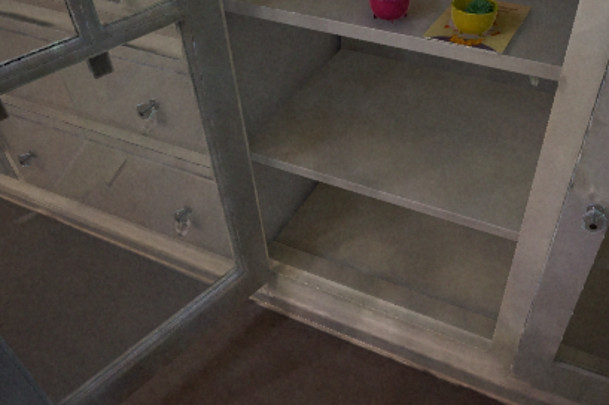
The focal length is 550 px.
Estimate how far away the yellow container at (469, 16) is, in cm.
67.5
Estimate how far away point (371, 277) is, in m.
1.136
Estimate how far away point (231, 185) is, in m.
0.935
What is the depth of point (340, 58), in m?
1.237
